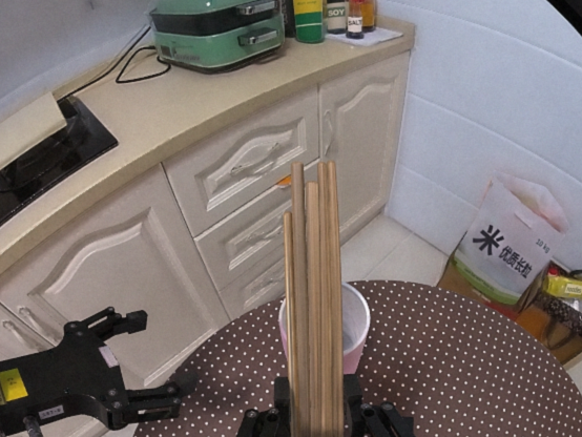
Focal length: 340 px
Please verify whether the lens is less than 40 centimetres from the tan wooden chopstick at (328, 401). Return a boolean. Answer: true
Compared with the rice bag at (495, 242), is the green electric cooker at (188, 21) farther from the camera? Return a boolean. Answer: false
The point at (361, 408) or the point at (369, 27): which one is farther away from the camera? Answer: the point at (369, 27)
How far does the point at (299, 345) lie from the point of view of this shot (centimetres)? Answer: 16.2 centimetres
I need to know which of the point at (346, 393) and the point at (12, 158) is farther from the camera. Answer: the point at (12, 158)
